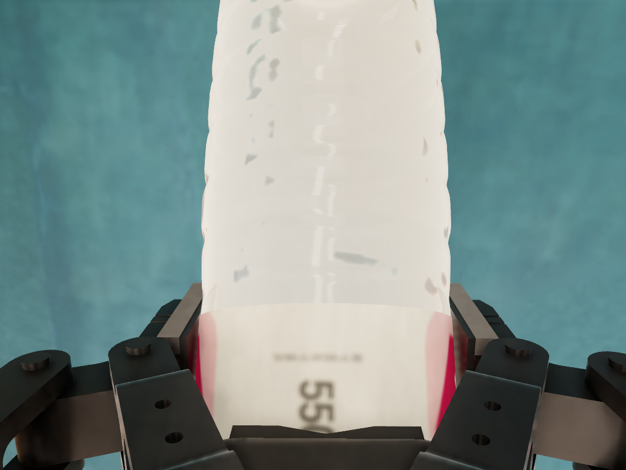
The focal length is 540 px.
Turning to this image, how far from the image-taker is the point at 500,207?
25.1cm

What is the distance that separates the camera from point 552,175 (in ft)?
0.796

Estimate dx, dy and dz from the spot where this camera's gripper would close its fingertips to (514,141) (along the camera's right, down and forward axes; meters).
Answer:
(0.086, -0.065, 0.085)

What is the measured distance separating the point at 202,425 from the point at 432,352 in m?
0.054

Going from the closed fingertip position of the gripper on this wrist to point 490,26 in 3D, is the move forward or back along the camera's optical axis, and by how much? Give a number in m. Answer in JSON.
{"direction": "forward", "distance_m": 0.068}

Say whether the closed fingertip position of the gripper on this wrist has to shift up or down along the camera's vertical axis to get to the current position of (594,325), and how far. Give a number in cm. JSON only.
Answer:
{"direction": "down", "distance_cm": 2.2}

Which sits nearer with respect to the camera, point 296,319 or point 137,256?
point 296,319

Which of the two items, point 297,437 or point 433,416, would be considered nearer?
point 297,437

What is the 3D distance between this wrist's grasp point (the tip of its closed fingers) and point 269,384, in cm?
5.1

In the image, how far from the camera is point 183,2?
232mm

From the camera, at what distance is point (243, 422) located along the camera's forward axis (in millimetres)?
105

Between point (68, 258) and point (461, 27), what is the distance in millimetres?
225

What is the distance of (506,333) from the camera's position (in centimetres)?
12.7

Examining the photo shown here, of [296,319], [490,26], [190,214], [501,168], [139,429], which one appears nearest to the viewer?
[139,429]

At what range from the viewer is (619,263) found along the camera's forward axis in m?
0.255

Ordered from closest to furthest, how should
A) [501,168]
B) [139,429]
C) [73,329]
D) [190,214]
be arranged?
[139,429] → [501,168] → [190,214] → [73,329]

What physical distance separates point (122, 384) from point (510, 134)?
20.2 centimetres

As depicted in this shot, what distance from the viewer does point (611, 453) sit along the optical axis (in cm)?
10.2

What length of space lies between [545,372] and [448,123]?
0.158m

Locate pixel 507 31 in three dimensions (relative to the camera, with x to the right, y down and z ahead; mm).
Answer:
(80, -84, 222)

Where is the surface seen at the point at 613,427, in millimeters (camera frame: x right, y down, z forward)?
(56, 36, 100)

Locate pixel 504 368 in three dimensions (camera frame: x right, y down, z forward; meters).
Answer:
(0.036, 0.025, 0.102)

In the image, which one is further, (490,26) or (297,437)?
(490,26)

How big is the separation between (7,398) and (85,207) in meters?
0.197

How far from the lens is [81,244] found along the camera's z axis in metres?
0.284

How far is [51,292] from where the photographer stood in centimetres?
29.8

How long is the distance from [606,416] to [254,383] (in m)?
0.067
